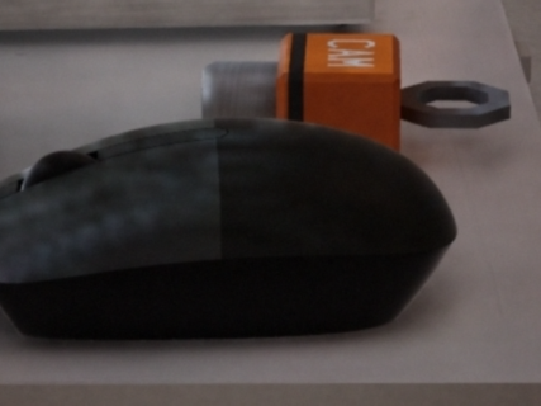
(1) Of the spot at pixel (25, 48) and the spot at pixel (170, 402), which is a longer way from the camera?
(A) the spot at pixel (25, 48)
(B) the spot at pixel (170, 402)
Solution: A
(2) Less than 300 mm from the camera: is that where the black mouse at (361, 213) is?
(A) No
(B) Yes
Solution: A
(3) What's the camera's distance to the spot at pixel (279, 250)?
(A) 562 mm
(B) 289 mm
(C) 149 mm
(D) 77 mm
Solution: A
(4) I need to know which is nearer the camera, the spot at pixel (411, 149) or the spot at pixel (56, 378).
(A) the spot at pixel (411, 149)
(B) the spot at pixel (56, 378)
Solution: B
(5) From the camera, how far is the spot at pixel (254, 163)?
(A) 569 mm
(B) 1336 mm
(C) 872 mm
Solution: A
